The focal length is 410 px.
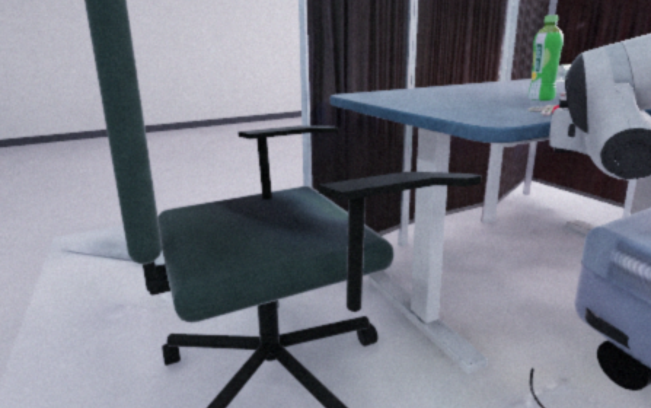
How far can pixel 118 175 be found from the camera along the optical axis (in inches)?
24.73

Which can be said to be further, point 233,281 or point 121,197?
point 233,281

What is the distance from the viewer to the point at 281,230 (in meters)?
0.959

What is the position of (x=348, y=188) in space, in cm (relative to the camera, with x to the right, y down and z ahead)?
(3.5, -2.5, 65.0)

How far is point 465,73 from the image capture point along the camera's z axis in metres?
1.751

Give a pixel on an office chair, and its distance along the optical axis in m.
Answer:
(210,281), 0.760 m

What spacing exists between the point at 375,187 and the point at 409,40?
1106 mm

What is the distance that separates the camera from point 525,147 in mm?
2284

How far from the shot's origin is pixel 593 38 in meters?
1.948

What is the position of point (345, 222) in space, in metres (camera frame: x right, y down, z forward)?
(0.046, 0.042, 1.000)

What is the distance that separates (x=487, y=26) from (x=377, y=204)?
0.887 meters

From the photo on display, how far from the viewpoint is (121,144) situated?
60.8 centimetres

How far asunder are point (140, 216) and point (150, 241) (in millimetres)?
48

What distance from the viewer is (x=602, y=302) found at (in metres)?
1.104

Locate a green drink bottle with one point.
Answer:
(548, 47)

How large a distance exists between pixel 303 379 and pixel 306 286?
0.318 metres

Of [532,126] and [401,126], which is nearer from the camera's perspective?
[532,126]

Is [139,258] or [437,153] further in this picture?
[437,153]

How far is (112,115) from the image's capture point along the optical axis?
59.1 cm
